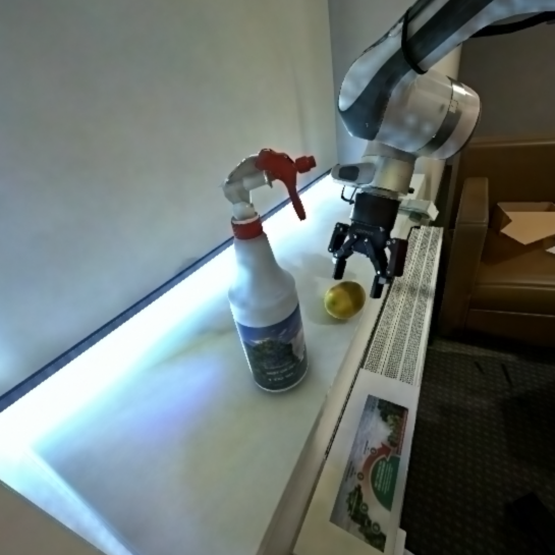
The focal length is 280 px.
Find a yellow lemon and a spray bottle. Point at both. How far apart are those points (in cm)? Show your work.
Yellow lemon: at (347, 303), depth ~ 46.6 cm
Spray bottle: at (265, 348), depth ~ 34.3 cm
Gap across the image ~ 12.1 cm
Depth gap = 46.6 - 34.3 = 12.3 cm
Distance = sqrt(gap across the image**2 + depth gap**2) = sqrt(12.1**2 + 12.3**2) = 17.3 cm
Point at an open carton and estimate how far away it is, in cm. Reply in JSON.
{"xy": [539, 226], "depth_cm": 115.4}
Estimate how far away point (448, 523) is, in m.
0.819
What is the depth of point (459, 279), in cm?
108.8
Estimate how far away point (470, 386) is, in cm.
117.4
